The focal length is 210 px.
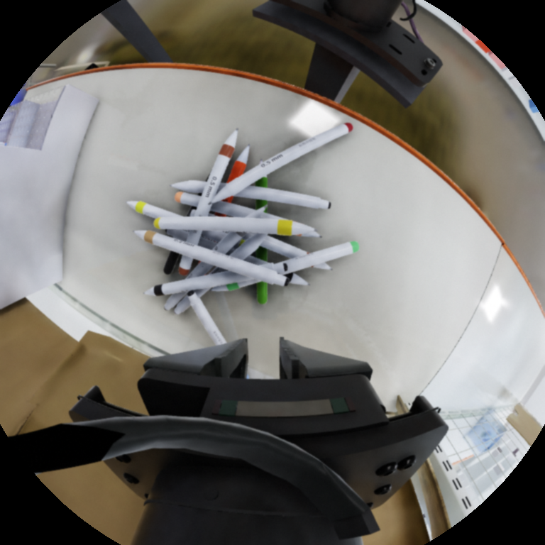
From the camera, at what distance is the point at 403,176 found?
0.166 m

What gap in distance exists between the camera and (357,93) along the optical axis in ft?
2.824

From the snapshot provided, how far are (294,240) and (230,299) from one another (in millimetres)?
80

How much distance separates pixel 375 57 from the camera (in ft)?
0.410

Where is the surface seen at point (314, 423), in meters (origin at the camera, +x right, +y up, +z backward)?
(0.009, -0.033, -0.038)

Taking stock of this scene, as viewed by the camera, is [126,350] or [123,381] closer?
[123,381]

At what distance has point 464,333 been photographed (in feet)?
0.699

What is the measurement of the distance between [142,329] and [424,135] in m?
1.584

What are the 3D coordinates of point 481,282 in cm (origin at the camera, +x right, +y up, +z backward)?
(28.4, -1.4, -19.3)

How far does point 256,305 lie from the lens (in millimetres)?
200

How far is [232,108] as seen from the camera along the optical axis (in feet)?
0.500

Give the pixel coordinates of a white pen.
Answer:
(270, 195)

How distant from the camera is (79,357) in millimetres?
131

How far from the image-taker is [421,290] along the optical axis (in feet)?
0.643

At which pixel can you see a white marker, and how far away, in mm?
(191, 224), 145 mm

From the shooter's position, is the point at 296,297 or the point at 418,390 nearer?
the point at 296,297

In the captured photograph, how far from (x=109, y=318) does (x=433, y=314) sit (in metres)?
0.395

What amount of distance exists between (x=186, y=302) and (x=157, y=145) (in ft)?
0.507

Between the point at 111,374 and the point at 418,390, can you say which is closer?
the point at 111,374
